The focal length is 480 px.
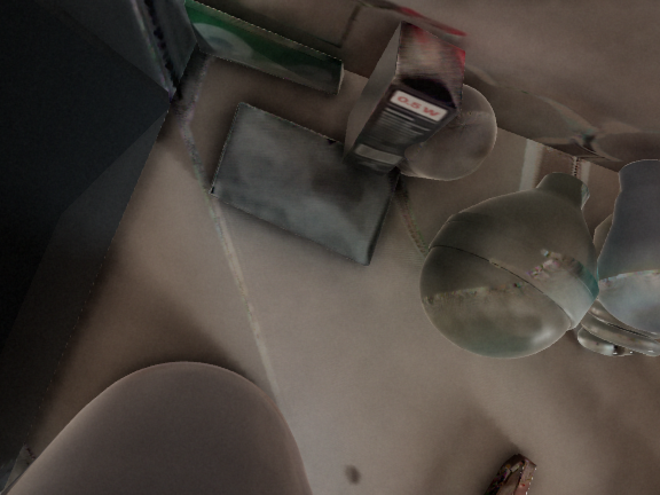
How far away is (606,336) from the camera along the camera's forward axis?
30.0 cm

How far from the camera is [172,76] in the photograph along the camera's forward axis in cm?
27.1

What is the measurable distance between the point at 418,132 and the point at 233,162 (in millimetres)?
107

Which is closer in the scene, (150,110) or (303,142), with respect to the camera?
(150,110)

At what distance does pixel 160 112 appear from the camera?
0.861 feet

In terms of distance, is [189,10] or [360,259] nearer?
[189,10]

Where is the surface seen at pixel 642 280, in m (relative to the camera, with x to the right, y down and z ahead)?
(0.151, 0.016, 0.244)

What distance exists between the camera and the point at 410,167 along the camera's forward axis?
0.868ft

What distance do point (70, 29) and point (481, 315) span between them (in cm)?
22.5

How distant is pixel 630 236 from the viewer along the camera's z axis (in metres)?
0.257

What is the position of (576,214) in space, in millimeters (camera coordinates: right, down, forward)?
(129, -17, 262)

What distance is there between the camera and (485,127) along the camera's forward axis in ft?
0.787

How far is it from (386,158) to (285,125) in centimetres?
6.2

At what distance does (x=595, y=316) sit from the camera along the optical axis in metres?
0.310

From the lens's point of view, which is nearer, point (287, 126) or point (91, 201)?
point (91, 201)

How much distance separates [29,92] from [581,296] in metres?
0.261

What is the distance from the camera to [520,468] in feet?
1.064
